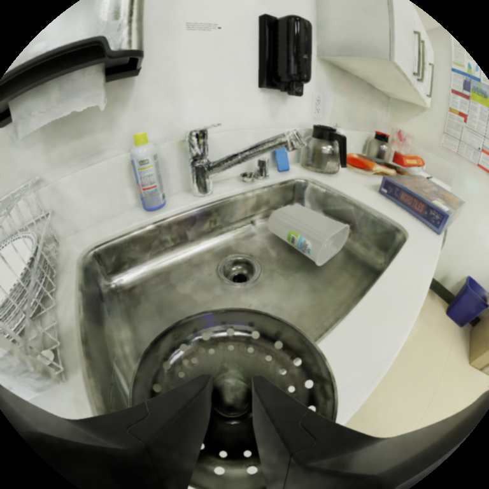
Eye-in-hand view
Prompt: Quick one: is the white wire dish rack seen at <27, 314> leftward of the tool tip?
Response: yep

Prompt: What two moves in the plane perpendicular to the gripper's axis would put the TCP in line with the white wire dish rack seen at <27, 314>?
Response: left: 24.3 centimeters, then down: 1.5 centimeters

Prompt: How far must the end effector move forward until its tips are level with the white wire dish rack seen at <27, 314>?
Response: about 6.1 centimeters

